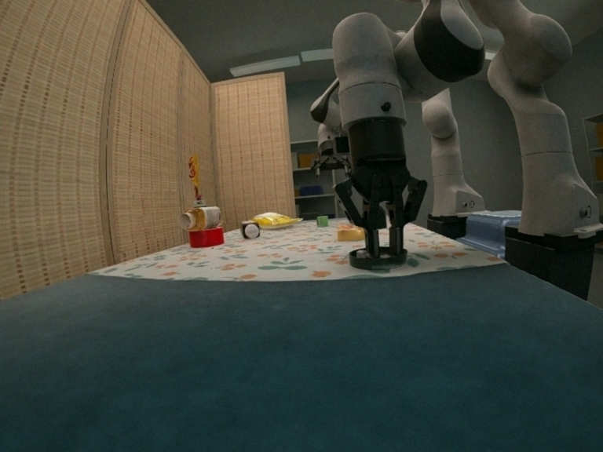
| range offset pixel (268,112) behind the red tape roll at pixel (208,235) | 82.9 centimetres |
| less depth (pixel (52,251) vs pixel (431,380)) | pixel (431,380) |
| estimated depth of pixel (559,149) | 26.5 centimetres |
| viewer distance to pixel (137,325) | 18.8 centimetres |
| depth to pixel (375,388) | 10.7 centimetres |
| camera range to pixel (487,402) | 7.5 centimetres |
